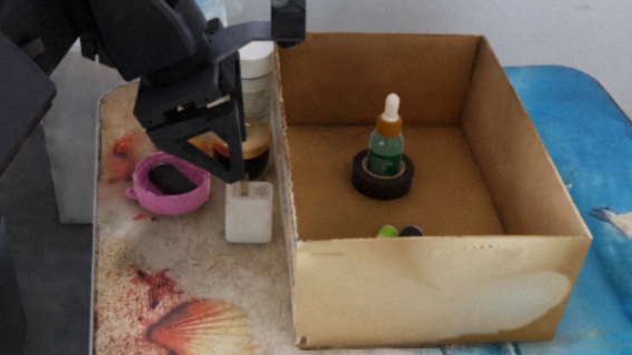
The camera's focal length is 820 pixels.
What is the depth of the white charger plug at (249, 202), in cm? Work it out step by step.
Physical size ≈ 5.4 cm
Endpoints: (249, 181), (249, 242)
Size in pixels = 242 − 181 = 61 px
Distance = focal length × physical size / size in pixels = 820 × 5.4 / 61 = 72.6 cm
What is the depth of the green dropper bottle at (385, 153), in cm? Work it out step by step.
Physical size ≈ 3.1 cm
Endpoints: (367, 151), (401, 155)
Size in pixels = √((401 − 367)² + (155 − 151)²) = 34 px
Distance = focal length × physical size / size in pixels = 820 × 3.1 / 34 = 74.8 cm
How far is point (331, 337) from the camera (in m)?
0.61
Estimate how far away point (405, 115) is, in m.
0.84
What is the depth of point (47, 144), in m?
1.27
